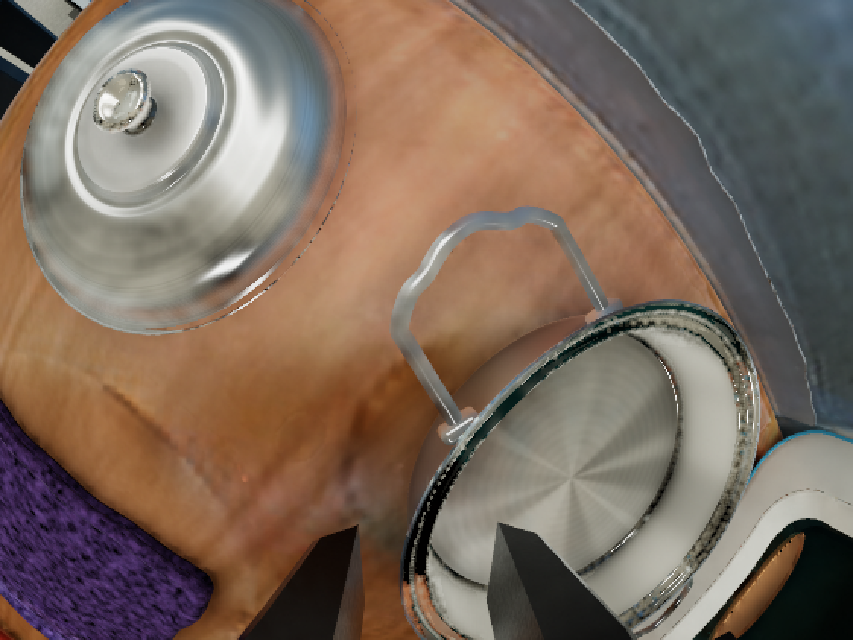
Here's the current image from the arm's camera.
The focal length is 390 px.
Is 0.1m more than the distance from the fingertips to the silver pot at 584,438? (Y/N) Y.
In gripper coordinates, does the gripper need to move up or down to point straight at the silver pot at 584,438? Up.
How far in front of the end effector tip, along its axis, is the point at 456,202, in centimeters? 1.8cm.
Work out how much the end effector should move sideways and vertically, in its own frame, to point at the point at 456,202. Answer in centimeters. Right: 0.7cm / up: 7.9cm.
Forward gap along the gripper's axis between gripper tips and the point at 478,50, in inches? 0.7in.
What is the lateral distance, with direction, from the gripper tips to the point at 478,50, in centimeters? Right: 1.3cm.
